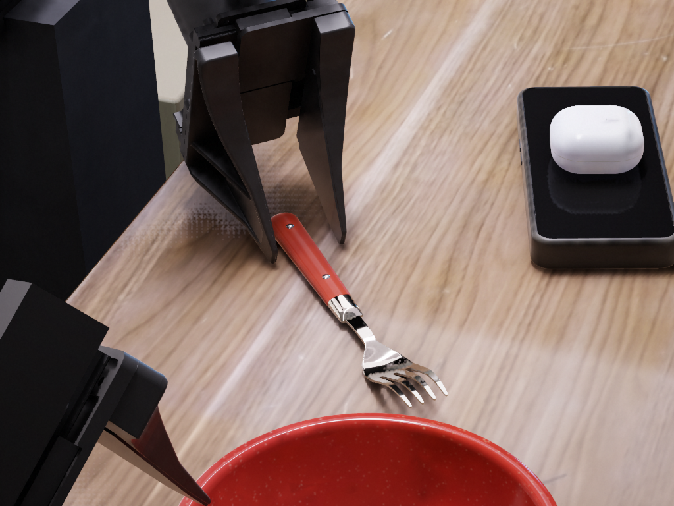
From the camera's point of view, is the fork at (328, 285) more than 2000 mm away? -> no
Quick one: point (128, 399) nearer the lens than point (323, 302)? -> yes
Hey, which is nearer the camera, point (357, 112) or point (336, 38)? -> point (336, 38)
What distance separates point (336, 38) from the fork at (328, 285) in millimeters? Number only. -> 130
